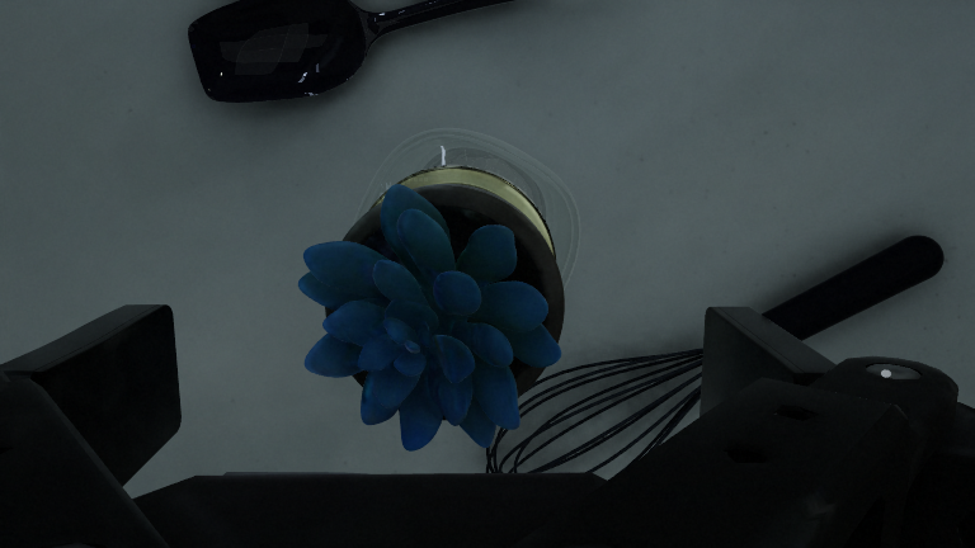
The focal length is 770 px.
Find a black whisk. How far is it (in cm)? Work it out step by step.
Pixel: (881, 273)
Edge pixels: (845, 269), (865, 309)
Apparent span = √((865 - 845)² + (309 - 269)²) = 45 px
Physical span ≈ 2.2 cm
Distance = focal length · physical span / apparent span = 770 · 2.2 / 45 = 37.6 cm
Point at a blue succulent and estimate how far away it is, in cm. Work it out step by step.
Pixel: (469, 327)
Edge pixels: (426, 185), (438, 428)
Apparent span = √((438 - 426)² + (428 - 185)²) = 243 px
Physical span ≈ 5.9 cm
Distance = focal length · physical span / apparent span = 770 · 5.9 / 243 = 18.7 cm
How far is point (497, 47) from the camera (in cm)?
39.8
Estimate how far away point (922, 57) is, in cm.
39.3
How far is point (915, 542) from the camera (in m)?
0.076
